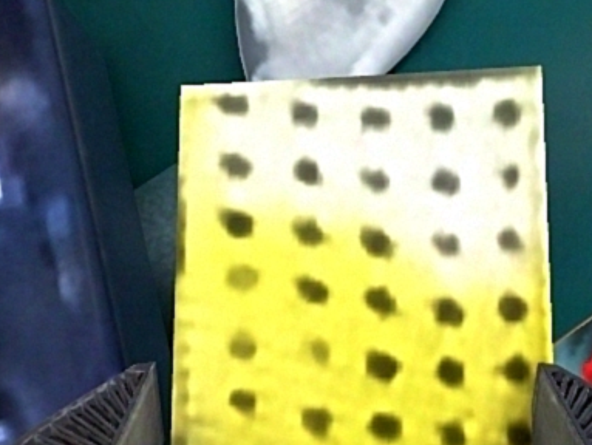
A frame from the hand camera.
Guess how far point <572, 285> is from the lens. Around 26.1 centimetres.
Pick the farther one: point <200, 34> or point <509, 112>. Point <200, 34> is the farther one.
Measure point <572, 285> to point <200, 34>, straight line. That's roughly 20.0 centimetres.
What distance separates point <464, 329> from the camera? I'd say 16.3 centimetres.
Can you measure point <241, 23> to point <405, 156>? Roughly 12.9 centimetres in a straight line.
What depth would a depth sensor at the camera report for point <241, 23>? Around 26.3 centimetres.
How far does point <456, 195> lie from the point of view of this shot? Its depth is about 16.6 centimetres.
